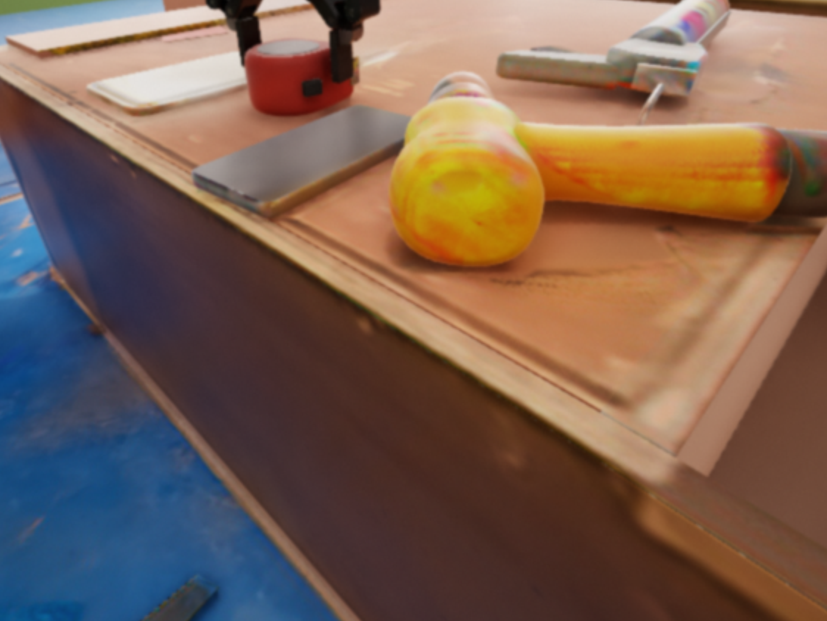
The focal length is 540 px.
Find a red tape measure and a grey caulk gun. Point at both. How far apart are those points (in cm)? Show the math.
Red tape measure: pixel (297, 66), depth ≈ 41.0 cm
Grey caulk gun: pixel (661, 64), depth ≈ 40.5 cm
Offset across the image ≈ 27.2 cm
Depth offset = 41.0 − 40.5 = 0.5 cm
Total distance = √(offset across the image² + depth offset²) = √(27.2² + 0.5²) = 27.2 cm
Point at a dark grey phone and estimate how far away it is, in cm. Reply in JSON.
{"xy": [303, 168], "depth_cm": 32.4}
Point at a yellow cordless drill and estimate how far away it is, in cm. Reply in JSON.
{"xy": [446, 178], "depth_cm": 22.3}
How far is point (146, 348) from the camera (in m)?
0.591
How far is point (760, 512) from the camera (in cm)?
15.0
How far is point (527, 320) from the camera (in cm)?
21.8
